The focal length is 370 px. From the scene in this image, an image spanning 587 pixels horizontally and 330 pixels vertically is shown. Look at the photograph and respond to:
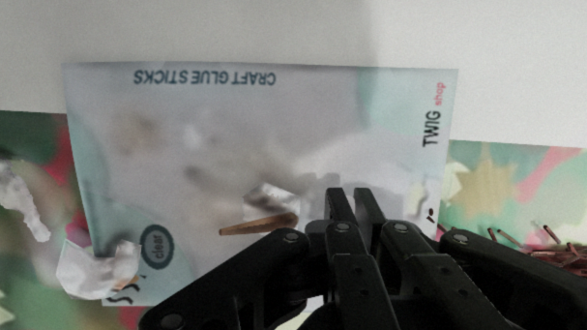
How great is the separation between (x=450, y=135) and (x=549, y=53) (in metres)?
0.060

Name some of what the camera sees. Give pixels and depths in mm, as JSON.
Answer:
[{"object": "stick", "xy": [244, 227], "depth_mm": 170}, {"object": "crumpled white scrap", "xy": [0, 176], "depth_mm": 191}]

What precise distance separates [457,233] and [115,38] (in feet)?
0.566

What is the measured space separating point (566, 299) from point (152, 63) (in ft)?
0.598

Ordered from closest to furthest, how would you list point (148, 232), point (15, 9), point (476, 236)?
point (476, 236), point (15, 9), point (148, 232)

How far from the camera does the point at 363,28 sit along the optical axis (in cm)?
17.9

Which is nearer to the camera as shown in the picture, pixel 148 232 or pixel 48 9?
pixel 48 9

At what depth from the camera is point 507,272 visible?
0.108 m

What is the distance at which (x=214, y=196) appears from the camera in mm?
206

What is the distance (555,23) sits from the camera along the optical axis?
0.597 feet

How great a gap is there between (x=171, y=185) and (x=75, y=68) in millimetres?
75

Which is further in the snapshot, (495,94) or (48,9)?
(495,94)

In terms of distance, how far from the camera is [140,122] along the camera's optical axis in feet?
0.601

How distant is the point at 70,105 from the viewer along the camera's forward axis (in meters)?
0.183

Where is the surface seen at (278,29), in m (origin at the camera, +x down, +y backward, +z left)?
(-0.065, -0.178, 0.008)

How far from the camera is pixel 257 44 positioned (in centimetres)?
17.9

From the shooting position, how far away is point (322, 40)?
0.180 meters

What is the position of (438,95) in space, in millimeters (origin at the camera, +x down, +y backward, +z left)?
(-35, -189, -74)
